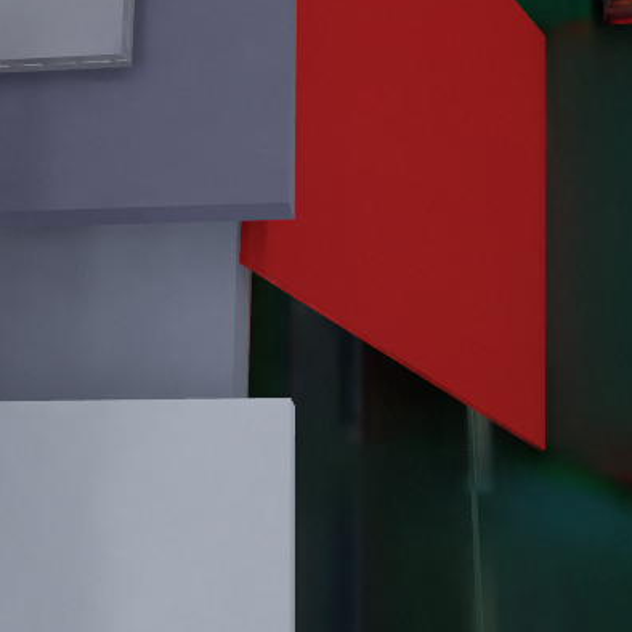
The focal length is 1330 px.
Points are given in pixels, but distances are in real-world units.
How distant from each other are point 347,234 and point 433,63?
8.62 inches

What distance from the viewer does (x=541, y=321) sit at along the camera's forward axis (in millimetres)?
1094

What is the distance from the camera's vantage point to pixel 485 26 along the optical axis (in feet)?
3.41

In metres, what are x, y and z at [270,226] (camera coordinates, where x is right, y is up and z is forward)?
(-0.024, 0.046, 0.689)

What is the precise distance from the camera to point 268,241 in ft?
2.25

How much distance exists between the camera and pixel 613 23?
116.3 centimetres

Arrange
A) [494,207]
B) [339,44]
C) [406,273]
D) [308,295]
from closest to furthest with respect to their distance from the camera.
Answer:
[308,295]
[339,44]
[406,273]
[494,207]

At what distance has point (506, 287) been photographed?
102.8 cm

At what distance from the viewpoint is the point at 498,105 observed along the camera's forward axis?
1049 millimetres

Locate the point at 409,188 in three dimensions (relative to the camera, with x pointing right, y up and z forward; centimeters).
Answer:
(6.1, 8.4, 87.5)

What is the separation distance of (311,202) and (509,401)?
1.089 ft

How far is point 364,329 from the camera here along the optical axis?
2.568ft

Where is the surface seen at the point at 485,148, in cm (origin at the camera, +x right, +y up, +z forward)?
(12.8, 12.7, 101.5)

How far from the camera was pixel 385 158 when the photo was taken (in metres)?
0.84

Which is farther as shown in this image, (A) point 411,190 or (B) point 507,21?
(B) point 507,21

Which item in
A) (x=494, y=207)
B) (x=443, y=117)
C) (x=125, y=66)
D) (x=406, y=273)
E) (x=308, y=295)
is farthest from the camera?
(x=494, y=207)

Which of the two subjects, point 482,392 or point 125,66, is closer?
point 125,66

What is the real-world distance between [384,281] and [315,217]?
95mm

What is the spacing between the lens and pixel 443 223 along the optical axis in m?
0.93

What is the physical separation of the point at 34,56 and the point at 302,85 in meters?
0.16

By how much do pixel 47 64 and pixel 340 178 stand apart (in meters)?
0.20

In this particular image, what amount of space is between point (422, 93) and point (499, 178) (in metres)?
0.15
